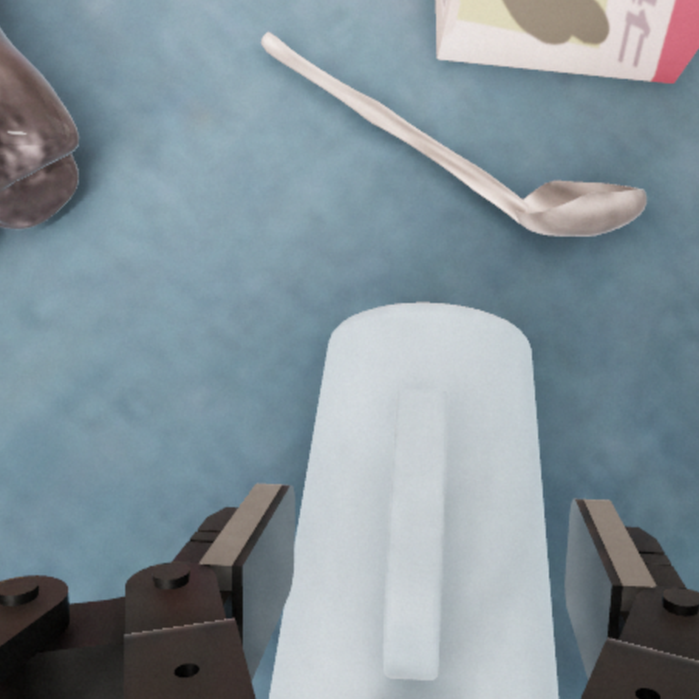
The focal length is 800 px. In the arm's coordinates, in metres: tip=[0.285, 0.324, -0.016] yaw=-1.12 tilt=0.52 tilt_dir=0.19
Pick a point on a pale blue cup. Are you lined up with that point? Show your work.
Pale blue cup: at (456, 449)
Going straight down, the gripper lands at: (416, 551)
Error right in the image ≈ 0.014 m
Error up in the image ≈ 0.029 m
Image right, in the arm's axes = (cos(yaw), sin(yaw)) = (cos(-1.12), sin(-1.12)) = (0.436, -0.900)
Image up, in the arm's axes = (-sin(yaw), cos(yaw)) = (0.900, 0.436)
Move = error right * image right + error up * image up = 0.014 * (0.436, -0.900) + 0.029 * (0.900, 0.436) = (0.032, 0.000) m
Target = tip + move = (0.285, 0.324) + (0.032, 0.000) = (0.317, 0.324) m
Length of the move = sqrt(0.032^2 + 0.000^2) = 0.032 m
Lined up (within 0.02 m)? 0.032 >= 0.02, so no
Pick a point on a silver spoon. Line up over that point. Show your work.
Silver spoon: at (596, 203)
Going straight down, the gripper lands at: (416, 551)
Error right in the image ≈ 0.068 m
Error up in the image ≈ 0.128 m
Image right, in the arm's axes = (cos(yaw), sin(yaw)) = (cos(-1.12), sin(-1.12)) = (0.436, -0.900)
Image up, in the arm's axes = (-sin(yaw), cos(yaw)) = (0.900, 0.436)
Move = error right * image right + error up * image up = 0.068 * (0.436, -0.900) + 0.128 * (0.900, 0.436) = (0.145, -0.005) m
Target = tip + move = (0.285, 0.324) + (0.145, -0.005) = (0.430, 0.319) m
Length of the move = sqrt(0.145^2 + (-0.005)^2) = 0.145 m
Lined up to begin with (within 0.02 m)? 0.145 >= 0.02, so no
